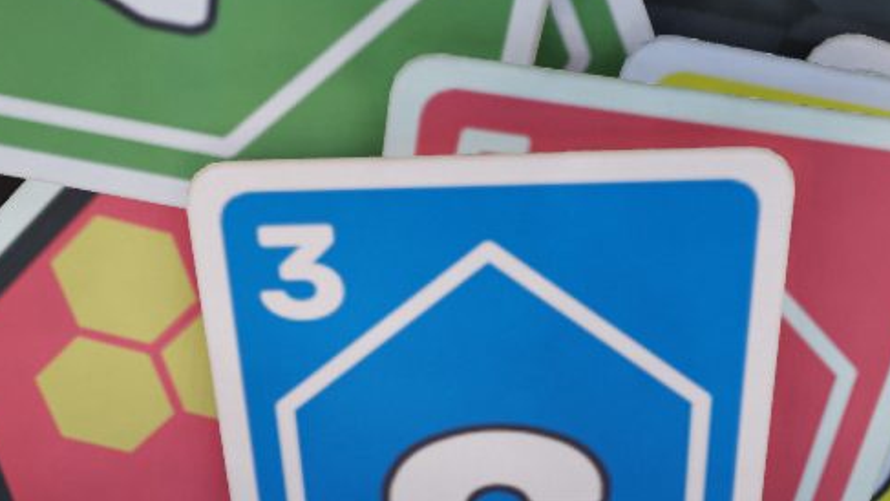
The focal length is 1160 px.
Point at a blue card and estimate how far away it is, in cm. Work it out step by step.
Position in the image: (426, 375)
Edges: (221, 441), (767, 441)
Apparent span = 767 - 221 = 546 px
Actual span ~ 5.6 cm
Distance = focal length * actual span / apparent span = 1160 * 5.6 / 546 = 11.9 cm
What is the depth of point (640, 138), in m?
0.106
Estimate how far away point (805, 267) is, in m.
0.111
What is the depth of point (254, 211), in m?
0.108
